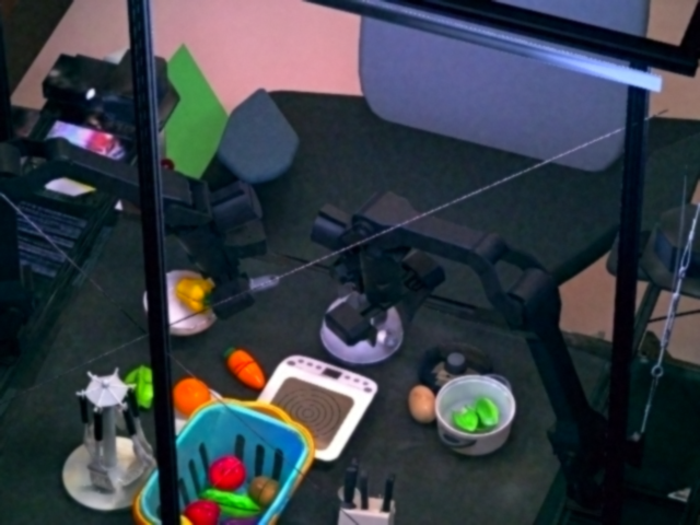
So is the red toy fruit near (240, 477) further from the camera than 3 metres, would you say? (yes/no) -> Yes.
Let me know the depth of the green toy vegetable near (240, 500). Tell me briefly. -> I'd estimate 4.02 metres.
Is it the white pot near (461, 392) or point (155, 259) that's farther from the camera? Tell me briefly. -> That's the white pot near (461, 392).
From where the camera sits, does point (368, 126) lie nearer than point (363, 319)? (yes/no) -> No.
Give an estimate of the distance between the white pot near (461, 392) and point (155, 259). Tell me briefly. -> Straight line: 0.97 metres.
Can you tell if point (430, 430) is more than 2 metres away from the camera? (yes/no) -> Yes.
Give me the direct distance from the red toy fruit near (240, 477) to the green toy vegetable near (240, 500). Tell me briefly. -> Straight line: 0.03 metres.
